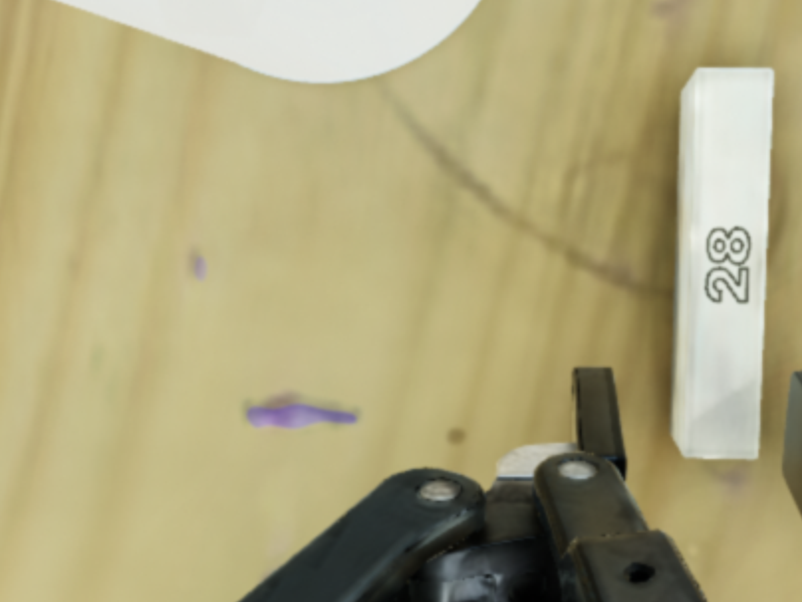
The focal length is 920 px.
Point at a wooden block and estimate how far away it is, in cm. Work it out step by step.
Location: (717, 378)
Edges: (712, 458), (727, 67)
Span in the image = sqrt((727 - 712)**2 + (458 - 67)**2) = 391 px
Physical span ~ 7.5 cm
Depth = focal length * physical span / span in the image = 920 * 7.5 / 391 = 17.6 cm
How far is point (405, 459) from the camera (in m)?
0.21
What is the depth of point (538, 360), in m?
0.20
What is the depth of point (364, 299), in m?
0.21
